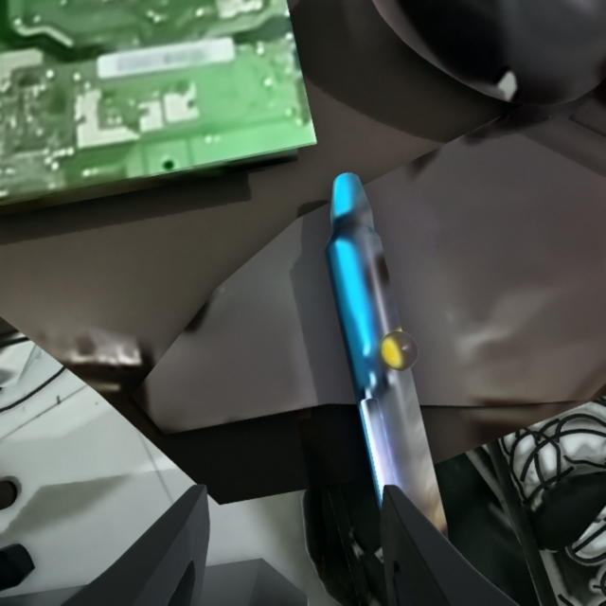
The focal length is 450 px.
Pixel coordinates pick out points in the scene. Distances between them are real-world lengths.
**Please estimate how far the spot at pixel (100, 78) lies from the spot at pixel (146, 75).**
Approximately 0.7 inches

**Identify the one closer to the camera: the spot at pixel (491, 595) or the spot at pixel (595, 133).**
The spot at pixel (491, 595)

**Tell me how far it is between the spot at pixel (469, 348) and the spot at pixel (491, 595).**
Approximately 4.6 inches

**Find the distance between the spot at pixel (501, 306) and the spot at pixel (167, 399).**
Approximately 5.2 inches

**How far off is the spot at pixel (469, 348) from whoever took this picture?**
Approximately 6.7 inches

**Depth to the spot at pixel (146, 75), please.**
Approximately 6.6 inches

